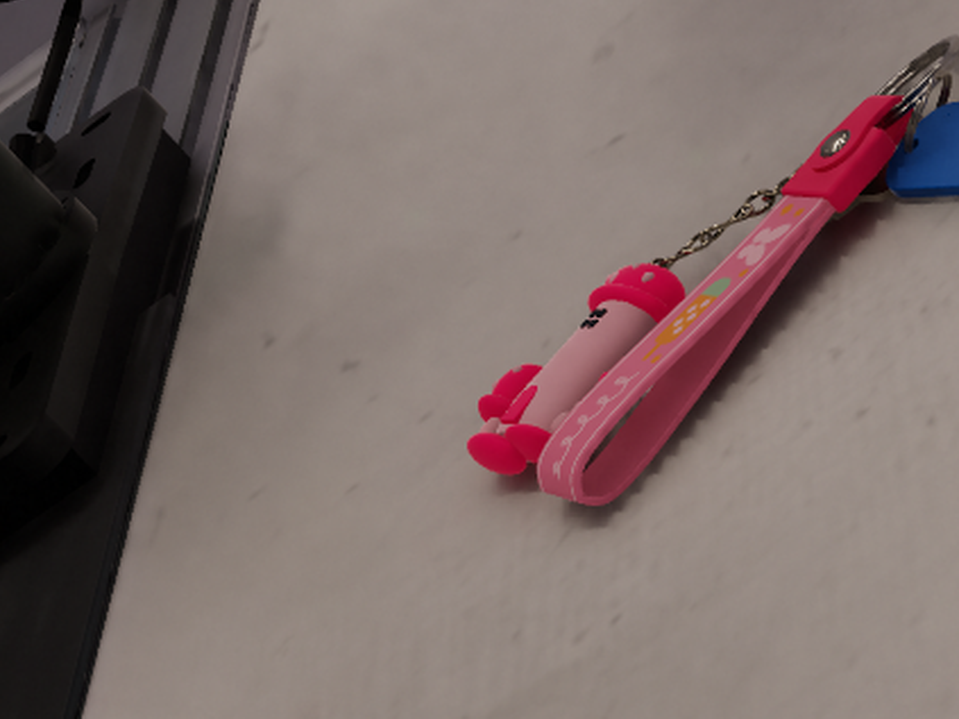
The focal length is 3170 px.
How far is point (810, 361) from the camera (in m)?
0.58
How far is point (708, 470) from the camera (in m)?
0.57
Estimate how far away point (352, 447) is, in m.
0.69
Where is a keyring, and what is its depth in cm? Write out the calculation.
Position in the image: (660, 339)
Opposite edges: (532, 462), (958, 36)
Apparent size = √((958 - 532)² + (462 - 36)²) = 602 px
Physical size ≈ 12.3 cm
Distance from the camera = focal length × physical size / apparent size = 3170 × 12.3 / 602 = 64.8 cm
